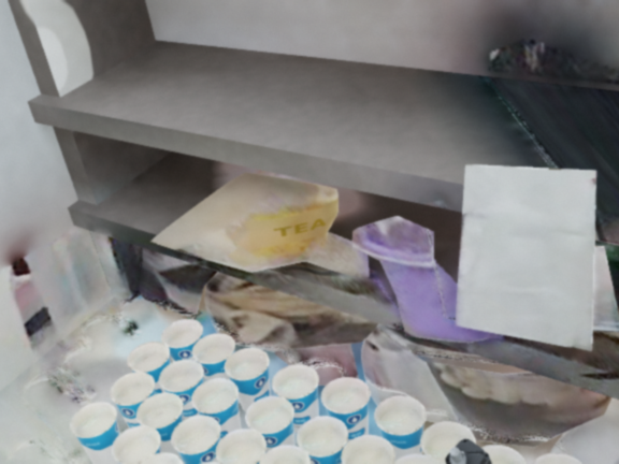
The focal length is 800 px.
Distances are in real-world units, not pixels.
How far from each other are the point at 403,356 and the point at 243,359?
0.265 m

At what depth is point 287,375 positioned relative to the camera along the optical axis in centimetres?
123.7

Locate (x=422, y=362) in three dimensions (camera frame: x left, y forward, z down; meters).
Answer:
(-0.164, 1.176, 0.190)

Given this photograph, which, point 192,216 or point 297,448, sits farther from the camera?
point 192,216

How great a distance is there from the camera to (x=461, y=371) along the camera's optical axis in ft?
3.815

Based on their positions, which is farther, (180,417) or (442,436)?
(180,417)

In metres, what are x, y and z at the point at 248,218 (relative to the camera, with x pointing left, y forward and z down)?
(0.090, 1.185, -0.020)

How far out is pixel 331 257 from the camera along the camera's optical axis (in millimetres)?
1160

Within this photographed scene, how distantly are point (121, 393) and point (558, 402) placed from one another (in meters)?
0.653

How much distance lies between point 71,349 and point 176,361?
308 mm

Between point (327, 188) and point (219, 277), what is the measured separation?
13.35 inches

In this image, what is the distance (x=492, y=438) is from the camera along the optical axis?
114.1cm

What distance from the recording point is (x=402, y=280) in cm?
106.0

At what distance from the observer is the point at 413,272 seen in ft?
3.435

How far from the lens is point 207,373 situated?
1285 mm

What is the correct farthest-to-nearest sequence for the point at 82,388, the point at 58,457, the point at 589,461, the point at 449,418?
the point at 82,388 > the point at 58,457 > the point at 449,418 > the point at 589,461

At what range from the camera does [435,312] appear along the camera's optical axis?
1.038m
